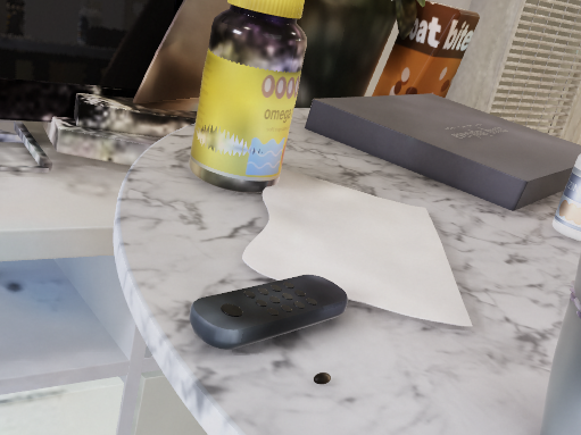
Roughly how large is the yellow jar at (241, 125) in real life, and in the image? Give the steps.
Real span ≈ 14.1 cm
Endpoints: (229, 189), (263, 13)
Apparent span = √((263 − 229)² + (189 − 13)²) = 179 px
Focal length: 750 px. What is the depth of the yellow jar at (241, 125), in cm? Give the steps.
Distance from the camera = focal length × real span / apparent span = 750 × 14.1 / 179 = 59.1 cm
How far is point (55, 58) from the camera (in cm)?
101.3
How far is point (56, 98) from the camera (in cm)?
102.9
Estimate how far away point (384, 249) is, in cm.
56.5
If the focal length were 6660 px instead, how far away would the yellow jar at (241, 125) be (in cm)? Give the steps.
Distance from the camera = focal length × real span / apparent span = 6660 × 14.1 / 179 = 524.6 cm
